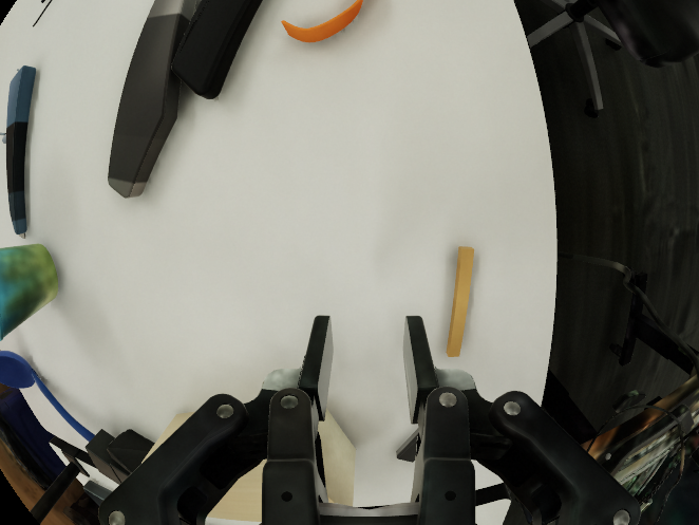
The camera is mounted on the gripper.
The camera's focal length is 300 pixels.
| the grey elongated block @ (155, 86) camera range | 11.7 centimetres |
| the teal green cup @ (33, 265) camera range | 14.3 centimetres |
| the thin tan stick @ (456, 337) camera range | 15.2 centimetres |
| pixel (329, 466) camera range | 14.3 centimetres |
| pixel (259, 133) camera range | 13.6 centimetres |
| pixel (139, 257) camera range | 16.0 centimetres |
